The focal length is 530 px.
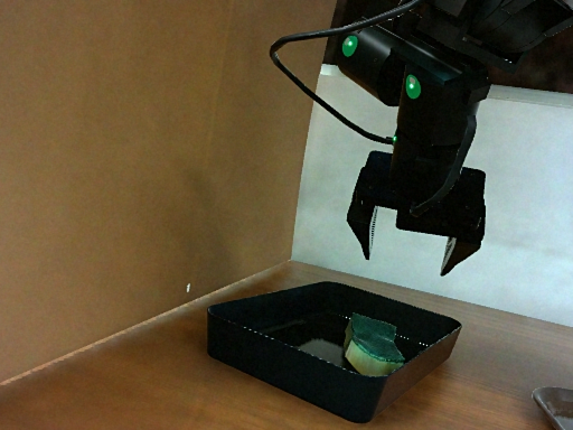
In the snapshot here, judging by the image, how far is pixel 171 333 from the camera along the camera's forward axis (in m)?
0.55

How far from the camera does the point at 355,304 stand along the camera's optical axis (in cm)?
69.3

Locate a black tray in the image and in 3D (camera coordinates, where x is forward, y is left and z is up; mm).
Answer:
(298, 342), at (577, -13, -137)

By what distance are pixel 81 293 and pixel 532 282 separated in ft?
2.46

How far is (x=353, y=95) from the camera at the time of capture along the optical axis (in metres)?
0.99

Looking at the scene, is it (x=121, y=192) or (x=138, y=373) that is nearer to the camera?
(x=138, y=373)

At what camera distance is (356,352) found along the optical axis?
0.52 meters

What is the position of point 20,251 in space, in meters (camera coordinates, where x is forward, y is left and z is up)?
(0.387, 0.193, -0.026)

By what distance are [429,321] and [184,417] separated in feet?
1.16

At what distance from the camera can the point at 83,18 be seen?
40.5 cm

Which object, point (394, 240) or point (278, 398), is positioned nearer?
point (278, 398)

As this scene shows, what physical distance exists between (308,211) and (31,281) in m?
0.67

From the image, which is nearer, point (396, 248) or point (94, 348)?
point (94, 348)

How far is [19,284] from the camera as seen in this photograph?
1.282 ft

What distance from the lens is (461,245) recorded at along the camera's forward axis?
43.9 centimetres

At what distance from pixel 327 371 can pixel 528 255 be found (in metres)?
0.62

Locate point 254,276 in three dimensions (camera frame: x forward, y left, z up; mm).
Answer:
(854, 51, -97)

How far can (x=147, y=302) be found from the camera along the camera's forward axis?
1.839ft
